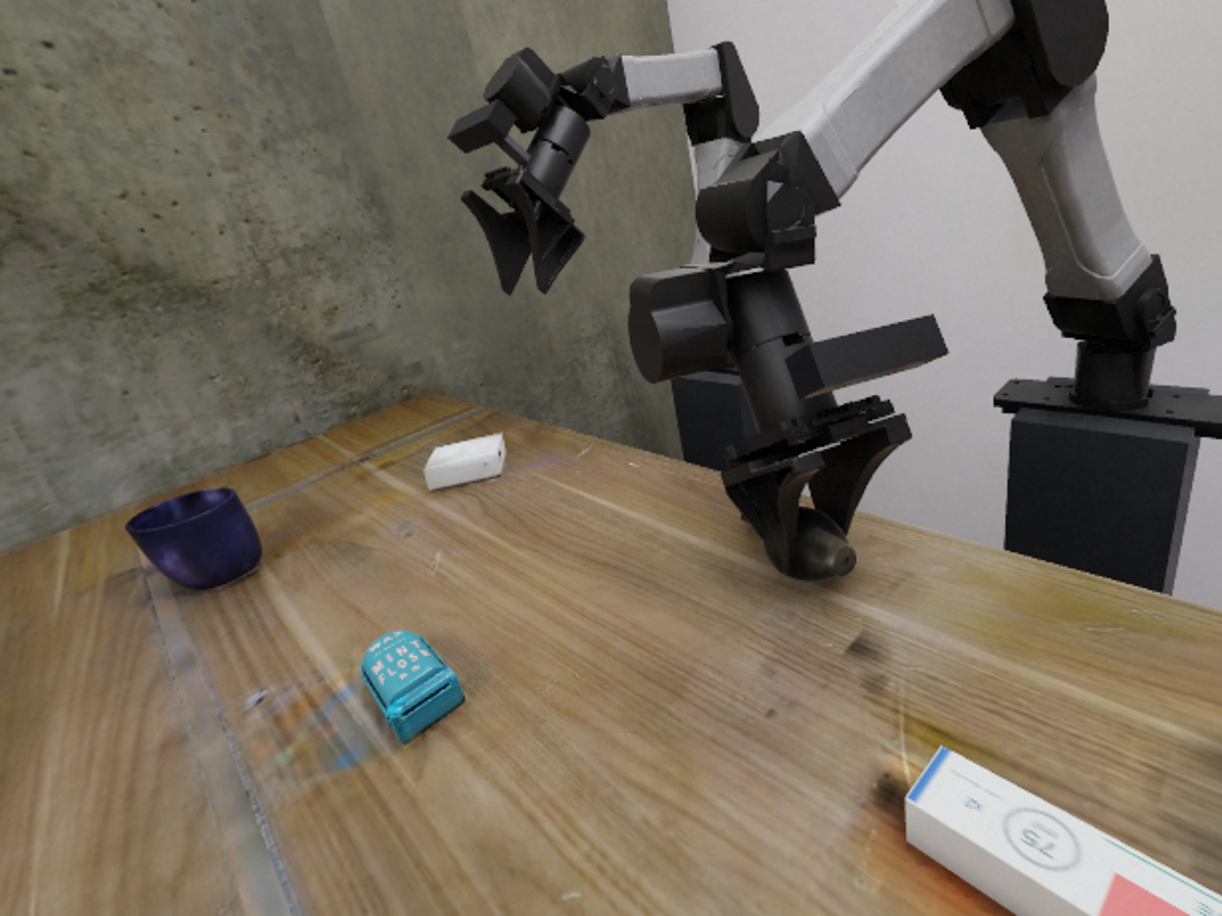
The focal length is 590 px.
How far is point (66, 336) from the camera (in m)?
0.816
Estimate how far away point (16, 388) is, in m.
0.792
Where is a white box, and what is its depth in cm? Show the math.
Location: (446, 467)
Edges: (424, 472), (506, 453)
Span in the image = √((506 − 424)² + (472 − 453)²) = 84 px
Actual span ≈ 10.6 cm
Depth = focal length × actual span ÷ span in the image = 590 × 10.6 ÷ 84 = 74.5 cm
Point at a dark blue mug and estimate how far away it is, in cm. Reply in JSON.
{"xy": [195, 535], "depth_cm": 57.9}
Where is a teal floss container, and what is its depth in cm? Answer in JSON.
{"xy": [412, 662], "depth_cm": 39.7}
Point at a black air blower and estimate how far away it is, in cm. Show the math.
Location: (811, 543)
Edges: (817, 582), (831, 518)
Span in the image = √((831 − 817)² + (582 − 518)²) = 66 px
Actual span ≈ 4.6 cm
Depth = focal length × actual span ÷ span in the image = 590 × 4.6 ÷ 66 = 41.1 cm
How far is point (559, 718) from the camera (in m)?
0.373
